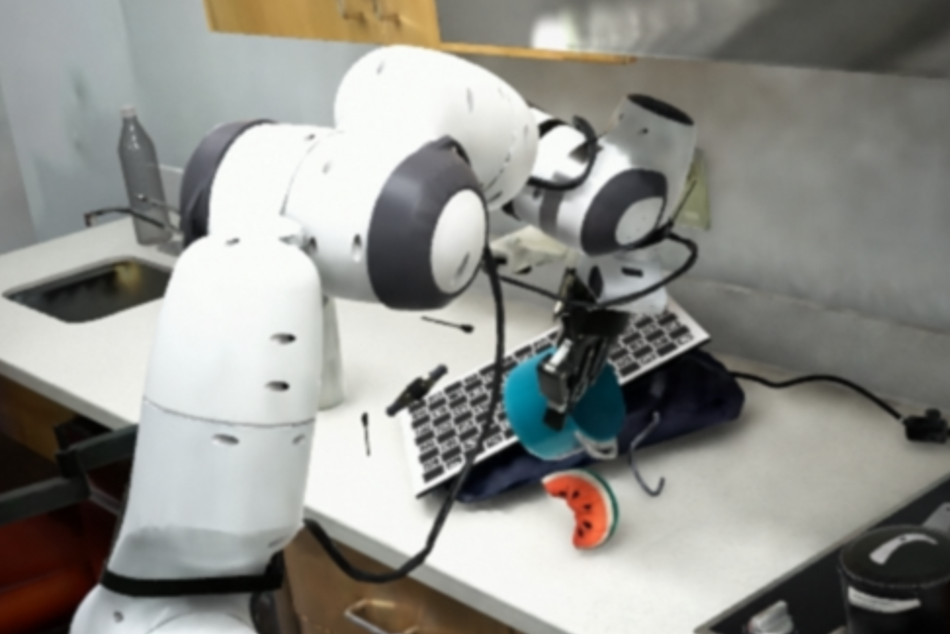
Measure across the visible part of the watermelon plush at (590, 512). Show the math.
Real span ≈ 8.7 cm
Endpoints: (569, 470), (605, 543)
Span in pixels = √((605 − 569)² + (543 − 470)²) = 81 px
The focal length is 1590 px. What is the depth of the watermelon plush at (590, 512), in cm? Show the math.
Depth = focal length × real span / span in pixels = 1590 × 8.7 / 81 = 170.8 cm
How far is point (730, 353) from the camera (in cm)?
217.4
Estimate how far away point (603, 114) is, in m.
2.252
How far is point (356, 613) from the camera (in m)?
1.907
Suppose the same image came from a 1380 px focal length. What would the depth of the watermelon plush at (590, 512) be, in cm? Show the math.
Depth = focal length × real span / span in pixels = 1380 × 8.7 / 81 = 148.2 cm
